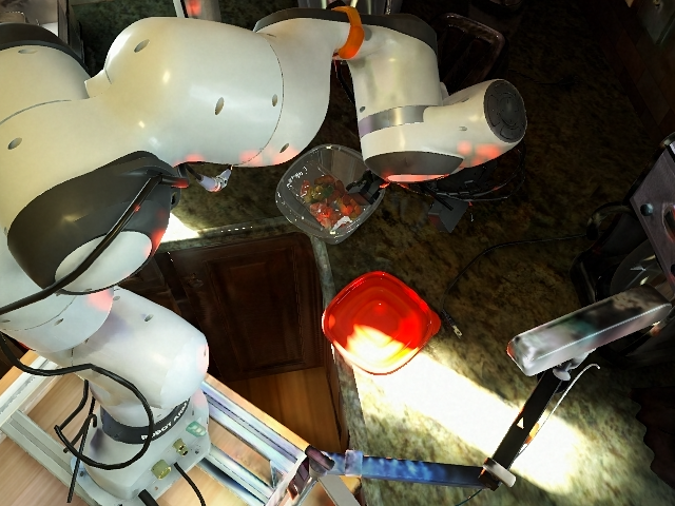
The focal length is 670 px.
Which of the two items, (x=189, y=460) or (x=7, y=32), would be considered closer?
(x=7, y=32)

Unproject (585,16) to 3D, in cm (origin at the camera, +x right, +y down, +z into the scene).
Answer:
(51.7, -49.3, 141.3)

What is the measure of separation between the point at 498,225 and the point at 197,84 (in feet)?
2.64

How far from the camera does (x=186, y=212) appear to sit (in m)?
1.18

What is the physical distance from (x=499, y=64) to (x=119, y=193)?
83.5 centimetres

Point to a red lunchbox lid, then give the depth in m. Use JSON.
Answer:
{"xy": [388, 336], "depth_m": 1.064}

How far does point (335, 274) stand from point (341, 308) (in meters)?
0.06

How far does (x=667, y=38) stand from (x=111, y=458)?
112.4 cm

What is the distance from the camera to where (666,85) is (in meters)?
1.19

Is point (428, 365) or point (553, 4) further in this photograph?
point (553, 4)

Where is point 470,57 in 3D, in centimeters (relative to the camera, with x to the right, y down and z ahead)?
(23.3, -34.2, 117.9)

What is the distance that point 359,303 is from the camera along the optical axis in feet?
3.59

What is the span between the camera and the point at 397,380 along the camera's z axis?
1.03 meters

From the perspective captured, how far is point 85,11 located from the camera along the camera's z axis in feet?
4.68

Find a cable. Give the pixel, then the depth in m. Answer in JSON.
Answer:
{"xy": [455, 325], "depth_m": 1.054}

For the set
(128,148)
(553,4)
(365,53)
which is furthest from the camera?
(553,4)

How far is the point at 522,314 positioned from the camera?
3.568 feet

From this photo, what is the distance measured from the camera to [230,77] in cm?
47.8

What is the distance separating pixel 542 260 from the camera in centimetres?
113.6
